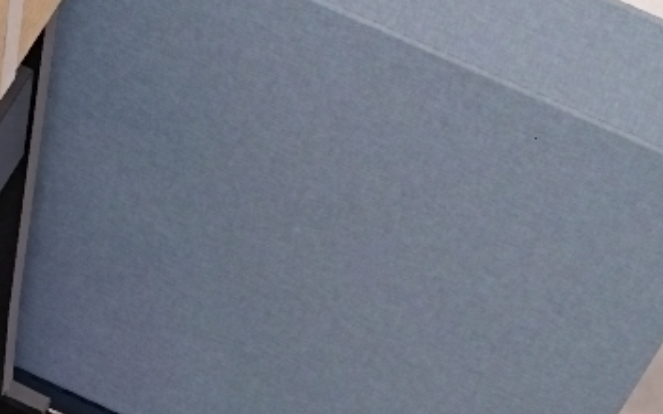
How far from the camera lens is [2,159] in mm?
1737

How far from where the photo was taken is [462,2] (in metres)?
1.594

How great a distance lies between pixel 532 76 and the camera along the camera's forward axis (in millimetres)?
1607

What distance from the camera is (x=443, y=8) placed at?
160.0cm

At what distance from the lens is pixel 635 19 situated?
5.133 feet

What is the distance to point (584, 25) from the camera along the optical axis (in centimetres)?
157.7

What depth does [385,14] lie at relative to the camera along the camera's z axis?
1615 millimetres
